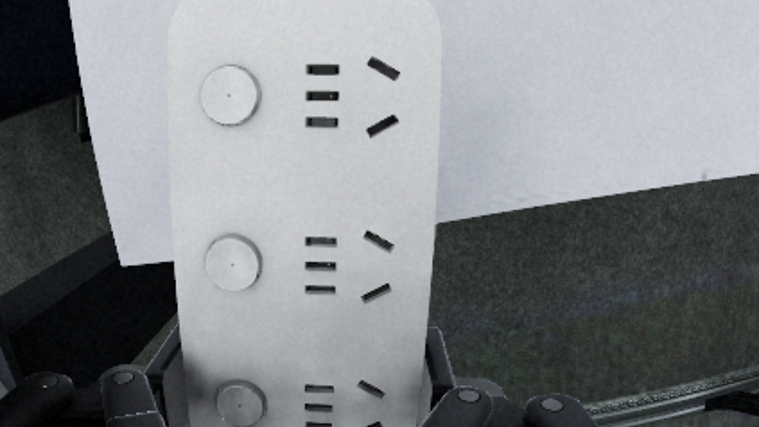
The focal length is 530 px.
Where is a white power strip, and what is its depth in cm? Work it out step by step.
Location: (275, 381)
Edge pixels: (170, 213), (436, 213)
Apparent size = 436 - 170 = 266 px
Actual size: about 6.6 cm
Distance from the camera = focal length * actual size / apparent size = 530 * 6.6 / 266 = 13.2 cm
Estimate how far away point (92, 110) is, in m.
0.299
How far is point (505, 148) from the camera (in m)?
0.278
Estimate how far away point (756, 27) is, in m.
0.234
